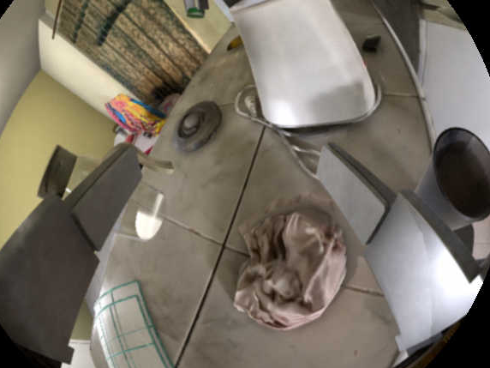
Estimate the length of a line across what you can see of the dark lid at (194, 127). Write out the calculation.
Physical size ≈ 13.1 cm
Endpoints: (174, 148), (217, 105)
Apparent size = √((217 - 174)² + (148 - 105)²) = 61 px
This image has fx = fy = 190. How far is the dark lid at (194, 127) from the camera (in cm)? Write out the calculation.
Distance from the camera = focal length × physical size / apparent size = 190 × 13.1 / 61 = 40.8 cm
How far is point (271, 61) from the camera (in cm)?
18.1
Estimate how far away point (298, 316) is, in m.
0.13
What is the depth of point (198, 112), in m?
0.41
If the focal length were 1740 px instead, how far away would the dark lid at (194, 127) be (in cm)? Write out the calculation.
Distance from the camera = focal length × physical size / apparent size = 1740 × 13.1 / 61 = 373.7 cm
